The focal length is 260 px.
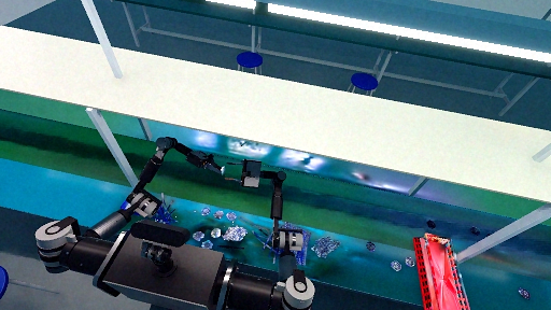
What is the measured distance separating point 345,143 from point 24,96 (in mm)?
2387

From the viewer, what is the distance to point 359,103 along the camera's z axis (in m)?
1.181

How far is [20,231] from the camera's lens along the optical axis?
2.042 metres

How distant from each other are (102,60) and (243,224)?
3.514 feet

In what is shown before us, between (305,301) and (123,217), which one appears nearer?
(305,301)

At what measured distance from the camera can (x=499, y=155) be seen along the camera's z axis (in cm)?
104.4

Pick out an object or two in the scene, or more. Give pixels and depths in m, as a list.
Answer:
- red basket (448,290): 1.265 m

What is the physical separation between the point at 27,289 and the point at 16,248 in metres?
0.366

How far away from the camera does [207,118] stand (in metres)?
1.028

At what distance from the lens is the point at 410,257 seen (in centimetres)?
139.5

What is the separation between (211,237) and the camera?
1382mm

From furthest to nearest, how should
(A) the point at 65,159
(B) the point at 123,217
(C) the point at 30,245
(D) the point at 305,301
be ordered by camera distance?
(C) the point at 30,245
(A) the point at 65,159
(B) the point at 123,217
(D) the point at 305,301

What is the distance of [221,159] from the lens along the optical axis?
172.6 cm

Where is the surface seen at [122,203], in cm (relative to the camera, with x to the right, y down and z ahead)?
(-86.5, 27.6, 145.8)

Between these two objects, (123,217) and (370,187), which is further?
(370,187)

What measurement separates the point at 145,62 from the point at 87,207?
0.861m

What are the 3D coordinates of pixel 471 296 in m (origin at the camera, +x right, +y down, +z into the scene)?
(0.993, 0.716, 1.307)

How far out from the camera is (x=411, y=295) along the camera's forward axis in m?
1.285
